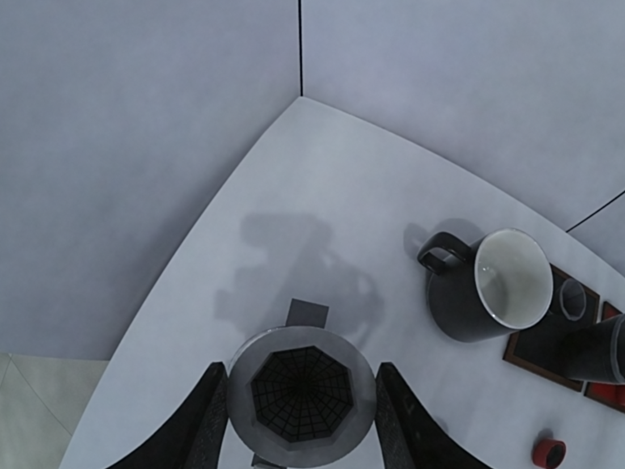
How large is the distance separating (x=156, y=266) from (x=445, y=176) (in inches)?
13.44

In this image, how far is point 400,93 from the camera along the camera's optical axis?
0.997 ft

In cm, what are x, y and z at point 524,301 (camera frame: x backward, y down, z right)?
(-23.5, 6.3, 19.7)

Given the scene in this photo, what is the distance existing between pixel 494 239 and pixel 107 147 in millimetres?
313

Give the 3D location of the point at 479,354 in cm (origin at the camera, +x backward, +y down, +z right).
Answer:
(-26.4, 12.2, 16.9)

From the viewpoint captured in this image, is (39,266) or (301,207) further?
(301,207)

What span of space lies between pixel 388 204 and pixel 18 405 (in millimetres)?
1697

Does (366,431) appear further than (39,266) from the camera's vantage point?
No

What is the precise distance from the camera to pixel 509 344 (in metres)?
0.262

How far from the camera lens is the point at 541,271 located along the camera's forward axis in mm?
215

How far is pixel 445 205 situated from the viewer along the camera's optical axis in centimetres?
32.4

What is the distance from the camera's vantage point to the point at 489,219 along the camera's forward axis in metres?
0.318

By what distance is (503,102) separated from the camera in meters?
0.240

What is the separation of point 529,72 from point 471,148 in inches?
4.87

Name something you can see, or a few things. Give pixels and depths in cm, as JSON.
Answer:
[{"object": "small red cap", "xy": [550, 459], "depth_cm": 20.6}, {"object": "black mug", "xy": [472, 287], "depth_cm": 20.5}, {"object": "sieve basket", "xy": [320, 415], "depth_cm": 13.0}, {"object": "small dark grey cup", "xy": [570, 307], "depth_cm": 22.9}]

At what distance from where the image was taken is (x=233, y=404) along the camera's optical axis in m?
0.106

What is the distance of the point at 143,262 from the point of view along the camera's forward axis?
273 mm

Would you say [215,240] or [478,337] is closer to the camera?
[478,337]
